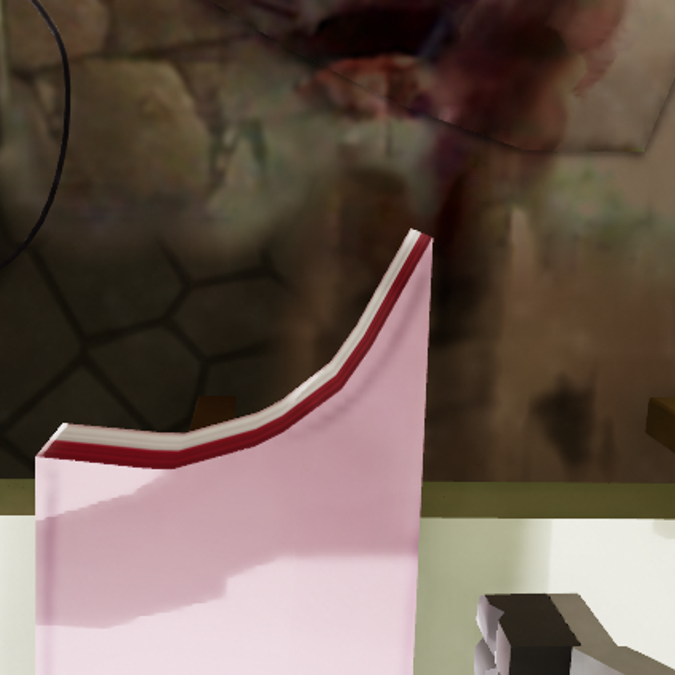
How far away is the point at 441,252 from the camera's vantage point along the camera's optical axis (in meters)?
1.05

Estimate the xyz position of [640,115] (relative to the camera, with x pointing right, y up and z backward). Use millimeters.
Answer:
(352, 259, -1020)

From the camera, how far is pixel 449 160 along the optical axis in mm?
1030

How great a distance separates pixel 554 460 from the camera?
1.12 meters

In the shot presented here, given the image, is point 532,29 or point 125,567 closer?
point 125,567

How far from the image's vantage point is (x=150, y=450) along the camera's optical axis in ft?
0.46

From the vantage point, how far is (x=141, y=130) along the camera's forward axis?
98.9 centimetres

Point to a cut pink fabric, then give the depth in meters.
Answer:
(297, 509), 0.133 meters

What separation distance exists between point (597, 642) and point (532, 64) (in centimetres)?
93.1

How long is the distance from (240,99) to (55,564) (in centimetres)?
91.9

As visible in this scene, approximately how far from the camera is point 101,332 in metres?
1.03

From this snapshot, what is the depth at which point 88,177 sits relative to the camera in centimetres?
99.4

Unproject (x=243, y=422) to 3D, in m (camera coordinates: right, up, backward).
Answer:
(-0.017, -0.015, -0.146)

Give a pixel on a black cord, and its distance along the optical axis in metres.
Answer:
(19, 249), 0.996 metres

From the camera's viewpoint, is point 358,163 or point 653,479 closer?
point 358,163

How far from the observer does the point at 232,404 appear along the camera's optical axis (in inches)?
40.20

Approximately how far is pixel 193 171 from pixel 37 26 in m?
0.24

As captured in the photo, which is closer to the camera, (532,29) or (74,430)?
(74,430)

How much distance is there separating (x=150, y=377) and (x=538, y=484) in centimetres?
92.1
